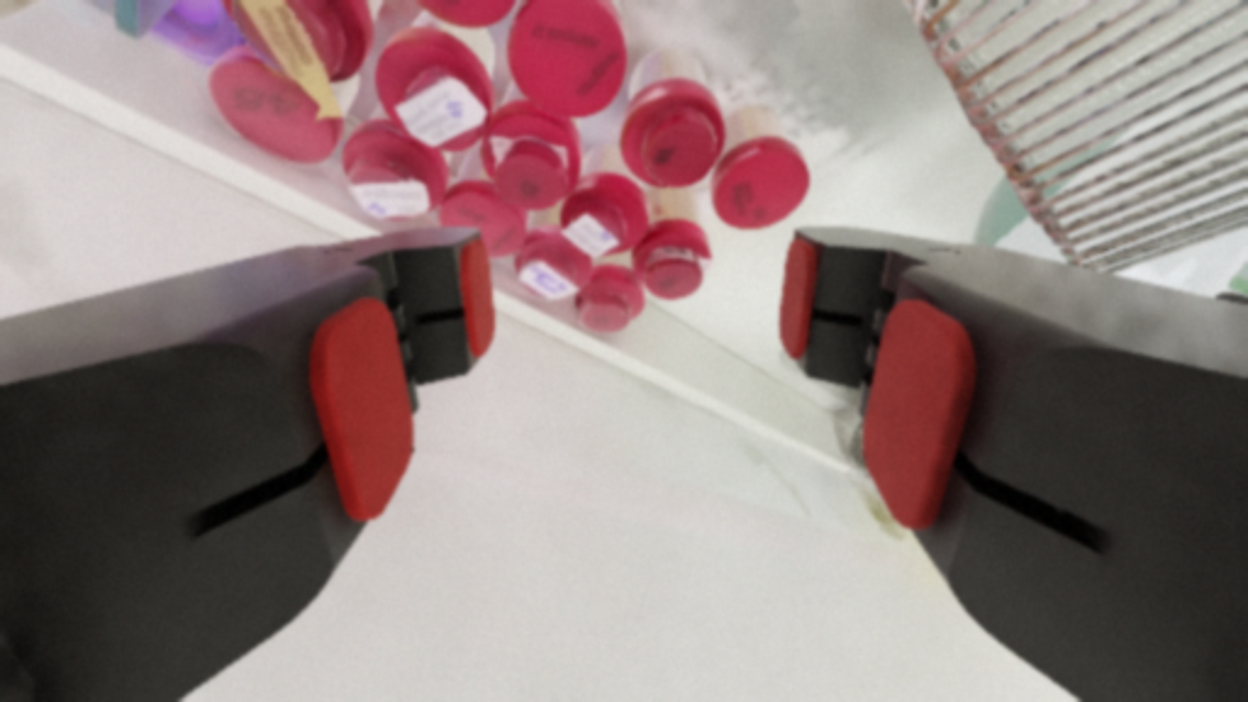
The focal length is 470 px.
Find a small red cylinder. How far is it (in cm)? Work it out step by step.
Location: (678, 276)
Edges: (643, 273), (701, 273)
Size in the image = 701 - 643 = 58 px
Real size ≈ 3.7 cm
Depth = focal length * real size / size in the image = 470 * 3.7 / 58 = 30.0 cm
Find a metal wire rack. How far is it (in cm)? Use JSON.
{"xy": [983, 101], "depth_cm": 13.5}
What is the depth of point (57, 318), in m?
0.057
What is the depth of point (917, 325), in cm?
7.2
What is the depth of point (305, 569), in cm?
6.4
